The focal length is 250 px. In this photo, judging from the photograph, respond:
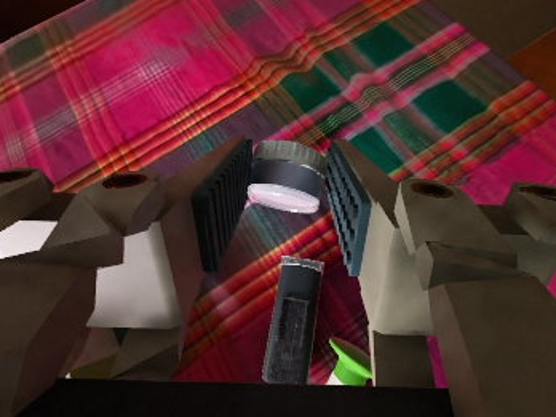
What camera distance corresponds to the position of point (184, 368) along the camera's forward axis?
17.1 centimetres

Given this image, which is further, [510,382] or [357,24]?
[357,24]

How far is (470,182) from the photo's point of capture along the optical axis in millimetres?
168

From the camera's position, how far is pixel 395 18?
214 millimetres

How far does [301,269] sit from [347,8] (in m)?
0.24

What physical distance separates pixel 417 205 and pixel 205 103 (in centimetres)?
22.6

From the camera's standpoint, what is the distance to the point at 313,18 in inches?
9.01

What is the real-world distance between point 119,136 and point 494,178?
0.978 ft

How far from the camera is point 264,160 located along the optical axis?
86 millimetres

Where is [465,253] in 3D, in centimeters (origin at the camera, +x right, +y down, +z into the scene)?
(1.9, 0.4, 2.4)

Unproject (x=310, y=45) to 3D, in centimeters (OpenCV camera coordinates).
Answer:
(3.2, -14.7, 22.1)

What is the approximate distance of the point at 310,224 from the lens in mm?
181

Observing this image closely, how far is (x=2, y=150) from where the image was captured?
246 mm

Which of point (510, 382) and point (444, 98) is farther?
point (444, 98)

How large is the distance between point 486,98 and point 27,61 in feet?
1.40

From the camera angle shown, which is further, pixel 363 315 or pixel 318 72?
pixel 318 72

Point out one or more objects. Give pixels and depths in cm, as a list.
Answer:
- small jar (289, 179): 8.2 cm
- dark grey flashlight (294, 349): 14.2 cm

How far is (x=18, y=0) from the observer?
0.79m
